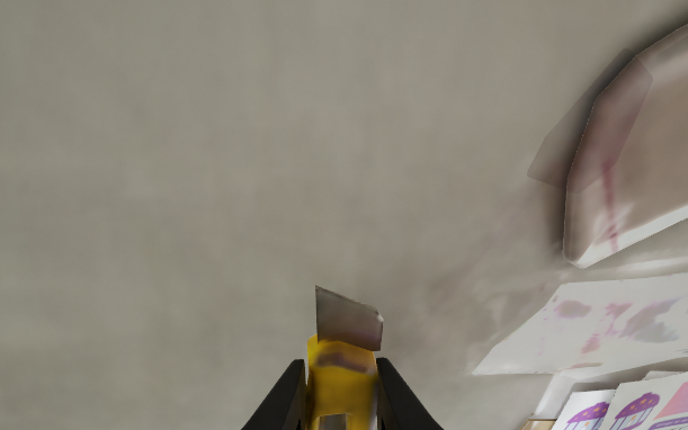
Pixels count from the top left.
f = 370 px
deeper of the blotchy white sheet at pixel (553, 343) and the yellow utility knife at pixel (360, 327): the blotchy white sheet
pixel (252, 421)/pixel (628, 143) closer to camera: pixel (252, 421)
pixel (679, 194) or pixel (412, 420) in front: pixel (412, 420)
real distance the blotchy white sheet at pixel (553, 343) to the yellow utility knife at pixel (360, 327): 130 millimetres
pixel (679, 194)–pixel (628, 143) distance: 37 millimetres
